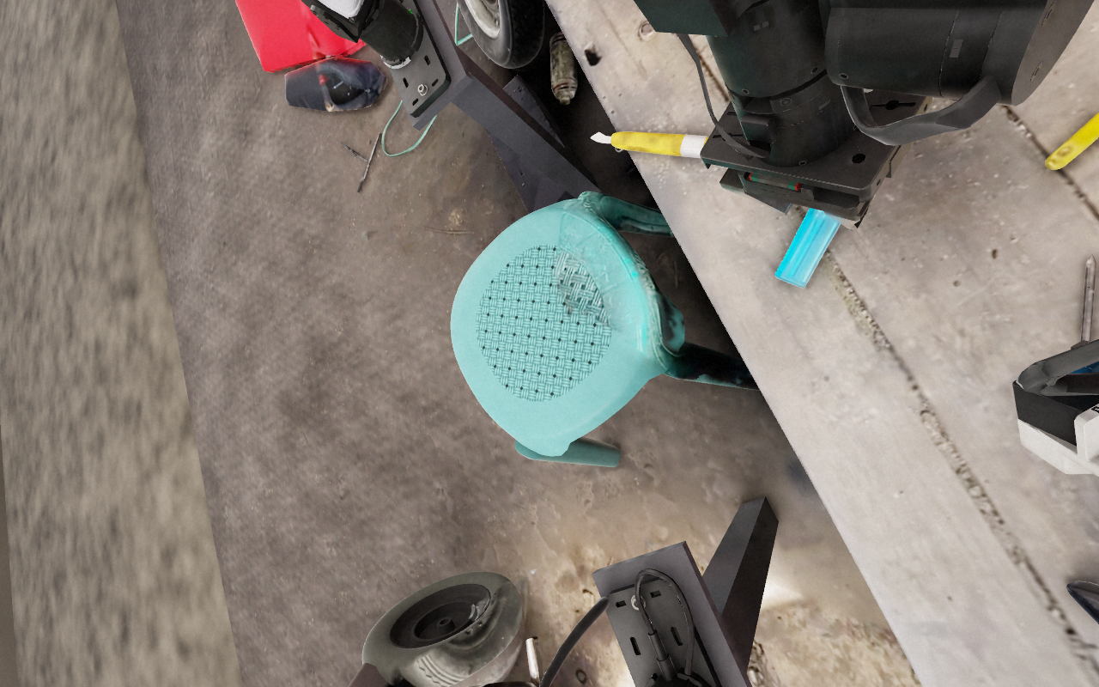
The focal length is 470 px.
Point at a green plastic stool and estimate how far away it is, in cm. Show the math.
Location: (561, 337)
Opposite edges: (520, 218), (624, 405)
Apparent span = √((624 - 520)² + (405 - 218)²) = 214 px
Actual span ≈ 30.6 cm
Depth = focal length × actual span / apparent span = 470 × 30.6 / 214 = 67.2 cm
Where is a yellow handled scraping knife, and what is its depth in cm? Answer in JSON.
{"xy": [655, 142], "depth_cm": 43.1}
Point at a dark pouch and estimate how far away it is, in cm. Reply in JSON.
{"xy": [361, 77], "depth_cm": 155.2}
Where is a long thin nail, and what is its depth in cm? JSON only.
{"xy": [1085, 323], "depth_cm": 29.5}
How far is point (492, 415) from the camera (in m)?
0.691
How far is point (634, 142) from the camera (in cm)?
44.1
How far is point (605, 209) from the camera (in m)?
0.695
